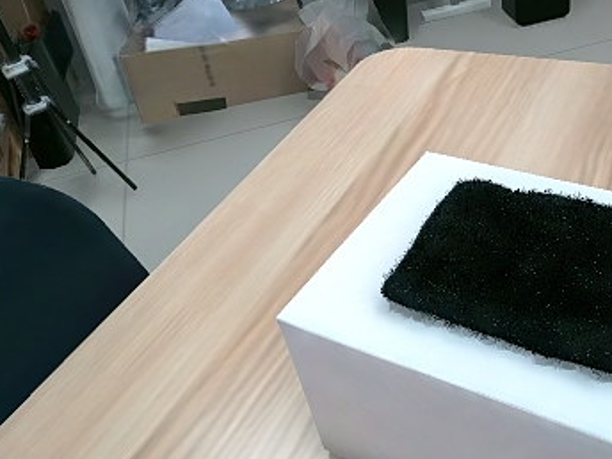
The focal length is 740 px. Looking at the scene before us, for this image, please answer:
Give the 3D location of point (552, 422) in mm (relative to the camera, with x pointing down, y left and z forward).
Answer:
(58, -73, 216)

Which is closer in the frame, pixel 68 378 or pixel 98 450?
pixel 98 450

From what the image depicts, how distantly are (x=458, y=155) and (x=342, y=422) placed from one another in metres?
0.226

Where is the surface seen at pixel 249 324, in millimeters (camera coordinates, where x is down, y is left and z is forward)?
(48, 28, 388)

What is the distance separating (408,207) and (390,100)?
0.810 feet

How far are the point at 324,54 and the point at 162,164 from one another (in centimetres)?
50.3

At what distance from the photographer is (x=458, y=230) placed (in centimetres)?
27.8

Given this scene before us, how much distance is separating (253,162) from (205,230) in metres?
1.420

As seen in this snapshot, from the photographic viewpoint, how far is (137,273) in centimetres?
46.9

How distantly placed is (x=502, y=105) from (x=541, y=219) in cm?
24.7

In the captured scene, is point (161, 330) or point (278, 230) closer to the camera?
point (161, 330)

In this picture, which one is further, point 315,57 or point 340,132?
point 315,57

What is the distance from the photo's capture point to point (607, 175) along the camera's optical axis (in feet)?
1.376

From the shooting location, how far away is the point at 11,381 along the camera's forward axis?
44.1 cm

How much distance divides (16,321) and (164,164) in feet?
5.029

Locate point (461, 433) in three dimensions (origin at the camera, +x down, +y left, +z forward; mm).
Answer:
(69, -53, 249)

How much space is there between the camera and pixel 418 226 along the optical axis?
0.296m

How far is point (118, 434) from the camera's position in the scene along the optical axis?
35.2 centimetres

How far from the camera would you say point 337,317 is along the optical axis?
0.269m

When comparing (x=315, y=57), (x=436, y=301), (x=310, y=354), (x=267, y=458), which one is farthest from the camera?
(x=315, y=57)

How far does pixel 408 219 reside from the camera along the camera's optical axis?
0.986 feet

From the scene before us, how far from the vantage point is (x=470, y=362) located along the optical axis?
239 millimetres

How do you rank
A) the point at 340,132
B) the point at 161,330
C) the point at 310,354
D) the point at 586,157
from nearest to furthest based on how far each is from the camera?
the point at 310,354
the point at 161,330
the point at 586,157
the point at 340,132
